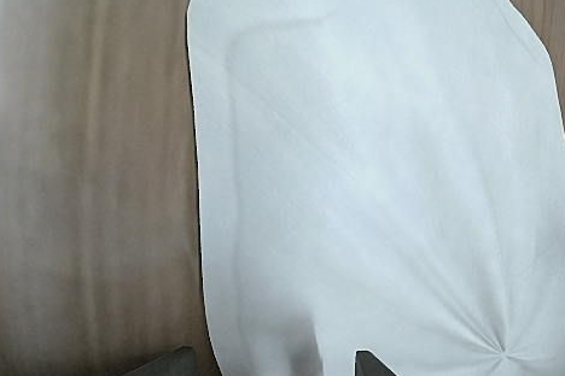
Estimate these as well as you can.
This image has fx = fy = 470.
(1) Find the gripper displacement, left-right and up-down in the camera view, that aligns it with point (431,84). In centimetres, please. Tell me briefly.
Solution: Approximately 3.9 centimetres right and 6.0 centimetres up.
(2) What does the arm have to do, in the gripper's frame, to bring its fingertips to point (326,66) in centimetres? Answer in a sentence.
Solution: Move the gripper 1.1 centimetres right, 6.5 centimetres up and 2.1 centimetres forward.
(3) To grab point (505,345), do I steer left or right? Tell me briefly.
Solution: Right for point (505,345).
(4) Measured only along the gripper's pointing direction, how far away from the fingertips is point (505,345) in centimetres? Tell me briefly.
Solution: 5.8 centimetres ahead.
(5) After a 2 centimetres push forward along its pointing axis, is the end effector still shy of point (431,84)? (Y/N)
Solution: Y
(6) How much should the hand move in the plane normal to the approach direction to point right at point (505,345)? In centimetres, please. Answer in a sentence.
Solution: The sideways and vertical offset from the gripper's axis to point (505,345) is 8.2 centimetres right and 3.9 centimetres down.
